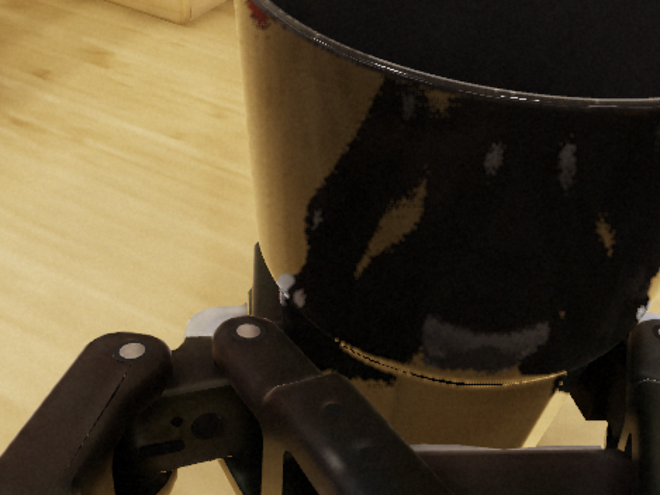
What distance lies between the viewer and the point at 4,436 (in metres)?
0.192

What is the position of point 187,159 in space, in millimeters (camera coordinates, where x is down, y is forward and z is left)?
(-36, 294, 57)

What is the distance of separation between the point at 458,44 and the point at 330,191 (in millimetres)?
68

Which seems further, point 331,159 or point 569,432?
point 569,432

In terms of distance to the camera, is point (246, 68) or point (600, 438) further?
point (600, 438)

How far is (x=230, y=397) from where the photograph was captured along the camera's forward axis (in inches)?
4.69

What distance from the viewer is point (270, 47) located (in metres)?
0.086

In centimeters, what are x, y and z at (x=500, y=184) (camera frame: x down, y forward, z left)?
(-0.7, 8.0, -1.8)

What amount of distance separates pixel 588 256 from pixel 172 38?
0.324 meters

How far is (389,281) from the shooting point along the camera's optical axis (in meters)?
0.096

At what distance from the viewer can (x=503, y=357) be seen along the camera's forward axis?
0.103 metres

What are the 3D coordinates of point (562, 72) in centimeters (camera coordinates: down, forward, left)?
(-3.3, 14.1, -4.4)

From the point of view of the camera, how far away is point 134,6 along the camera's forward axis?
0.391m

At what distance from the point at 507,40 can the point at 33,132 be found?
22.2cm

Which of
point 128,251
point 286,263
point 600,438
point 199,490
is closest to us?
point 286,263

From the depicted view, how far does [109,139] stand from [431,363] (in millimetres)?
230

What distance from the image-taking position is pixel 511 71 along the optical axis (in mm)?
146

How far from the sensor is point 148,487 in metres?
0.119

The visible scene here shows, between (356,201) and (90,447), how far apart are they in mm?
47

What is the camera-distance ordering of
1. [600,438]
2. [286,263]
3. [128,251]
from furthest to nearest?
[128,251] → [600,438] → [286,263]

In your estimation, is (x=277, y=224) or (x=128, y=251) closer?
(x=277, y=224)

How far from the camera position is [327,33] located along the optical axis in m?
0.134
